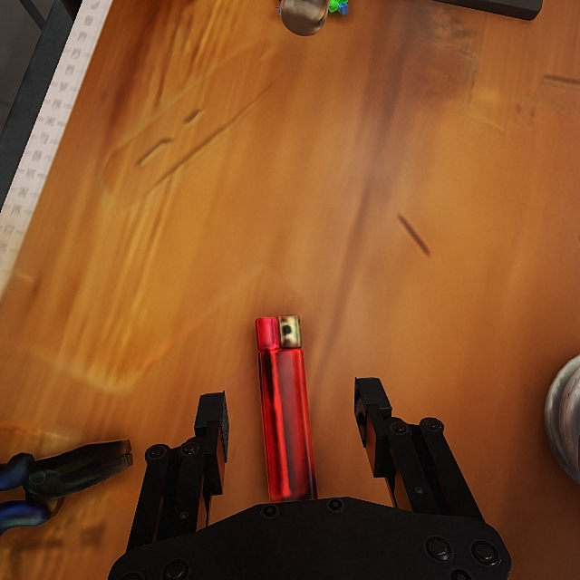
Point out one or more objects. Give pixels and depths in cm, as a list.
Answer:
- blue handled pliers [81, 461]: 20.3 cm
- red lighter [279, 417]: 20.7 cm

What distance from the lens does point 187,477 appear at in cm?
13.5

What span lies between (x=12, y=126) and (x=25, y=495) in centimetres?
75.4

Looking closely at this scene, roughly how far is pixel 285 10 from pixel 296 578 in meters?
0.184

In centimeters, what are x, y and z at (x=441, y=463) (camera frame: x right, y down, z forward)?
(4.3, 4.9, 13.3)

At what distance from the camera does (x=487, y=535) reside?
0.111 metres

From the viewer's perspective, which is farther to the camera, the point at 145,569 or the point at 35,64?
the point at 35,64

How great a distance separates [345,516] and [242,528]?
25mm

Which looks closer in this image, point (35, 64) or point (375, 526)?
point (375, 526)

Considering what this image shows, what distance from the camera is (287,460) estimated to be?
0.204m

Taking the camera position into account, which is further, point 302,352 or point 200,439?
point 302,352

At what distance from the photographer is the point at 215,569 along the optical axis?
0.348ft

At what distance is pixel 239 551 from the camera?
11.0 centimetres

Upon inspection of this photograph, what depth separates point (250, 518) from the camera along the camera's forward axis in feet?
0.384

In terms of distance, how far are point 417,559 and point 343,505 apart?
21 mm

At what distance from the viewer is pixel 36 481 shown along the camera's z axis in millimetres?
199

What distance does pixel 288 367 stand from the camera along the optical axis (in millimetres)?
211

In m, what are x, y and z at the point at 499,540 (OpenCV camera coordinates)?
(0.048, 0.058, 0.109)
